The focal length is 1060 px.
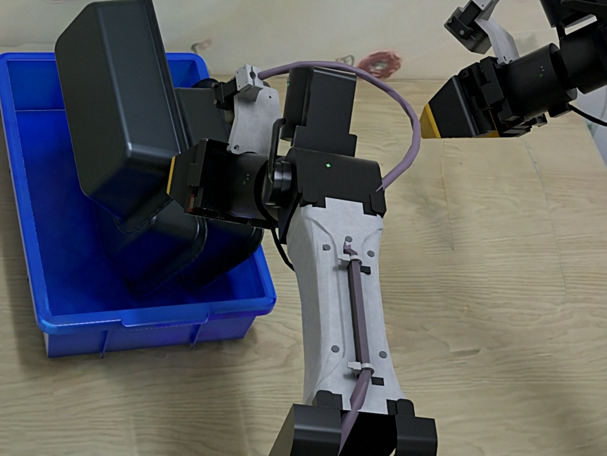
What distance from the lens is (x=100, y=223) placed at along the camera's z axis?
1156mm

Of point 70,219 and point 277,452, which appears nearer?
point 277,452

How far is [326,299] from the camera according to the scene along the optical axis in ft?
2.297

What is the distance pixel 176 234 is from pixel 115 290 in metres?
0.114

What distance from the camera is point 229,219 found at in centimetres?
93.7

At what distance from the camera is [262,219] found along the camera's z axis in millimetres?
908

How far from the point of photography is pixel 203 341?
1.172m

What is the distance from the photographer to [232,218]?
3.082 ft

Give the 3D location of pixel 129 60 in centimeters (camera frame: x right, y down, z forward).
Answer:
(-17.1, -16.4, 104.1)

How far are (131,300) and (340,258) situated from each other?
518 millimetres

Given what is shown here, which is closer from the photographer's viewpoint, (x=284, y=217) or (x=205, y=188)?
(x=284, y=217)

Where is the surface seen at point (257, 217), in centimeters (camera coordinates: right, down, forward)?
(-4.0, -0.9, 90.7)

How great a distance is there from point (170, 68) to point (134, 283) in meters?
0.288

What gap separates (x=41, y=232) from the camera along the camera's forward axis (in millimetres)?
1198

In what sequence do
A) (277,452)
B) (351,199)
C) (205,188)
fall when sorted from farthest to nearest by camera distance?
(205,188) > (351,199) > (277,452)

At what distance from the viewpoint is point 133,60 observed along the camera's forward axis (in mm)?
1043

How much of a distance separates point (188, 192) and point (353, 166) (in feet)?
0.617
